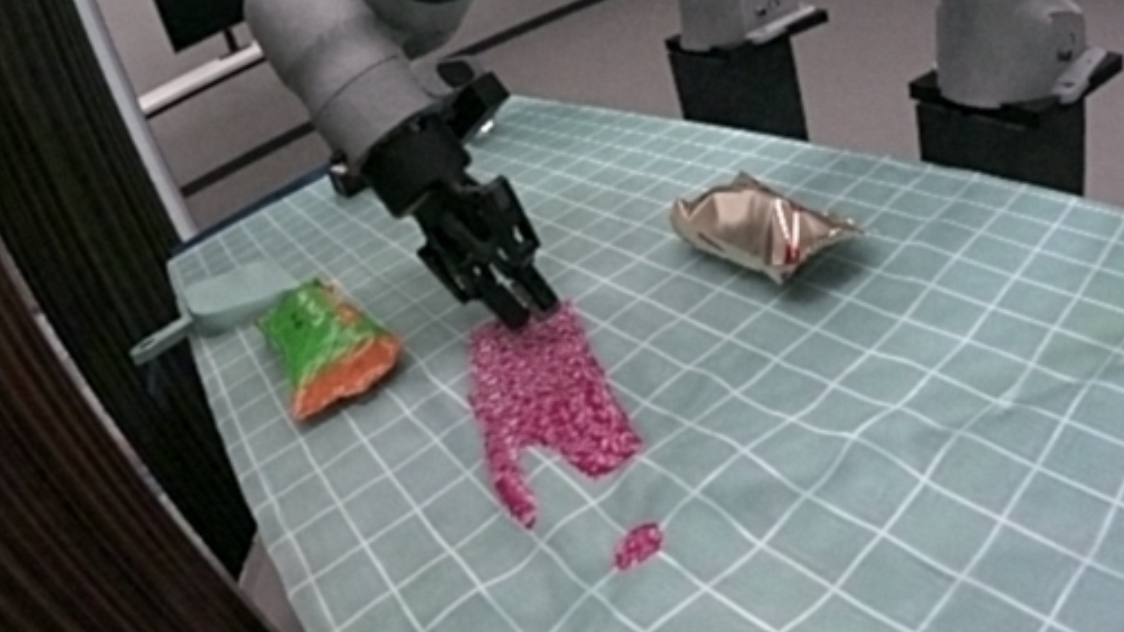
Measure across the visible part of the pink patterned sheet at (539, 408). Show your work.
Actual size ≈ 8.9 cm
Edges: (481, 432), (606, 382)
Size in pixels = √((606 - 481)² + (432 - 382)²) = 135 px
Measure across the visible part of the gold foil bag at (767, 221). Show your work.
Actual size ≈ 5.8 cm
Edges: (748, 266), (779, 195)
Size in pixels = √((779 - 748)² + (266 - 195)²) = 77 px
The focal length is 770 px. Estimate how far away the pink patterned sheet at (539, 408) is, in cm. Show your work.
Depth = focal length · actual size / size in pixels = 770 · 8.9 / 135 = 50.8 cm
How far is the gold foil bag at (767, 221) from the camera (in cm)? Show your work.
Depth = focal length · actual size / size in pixels = 770 · 5.8 / 77 = 58.0 cm
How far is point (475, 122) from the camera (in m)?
0.577
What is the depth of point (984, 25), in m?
0.659
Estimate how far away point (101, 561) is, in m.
0.427
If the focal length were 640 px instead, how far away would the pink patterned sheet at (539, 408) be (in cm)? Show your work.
Depth = focal length · actual size / size in pixels = 640 · 8.9 / 135 = 42.2 cm
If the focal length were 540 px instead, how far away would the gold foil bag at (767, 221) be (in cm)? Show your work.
Depth = focal length · actual size / size in pixels = 540 · 5.8 / 77 = 40.7 cm
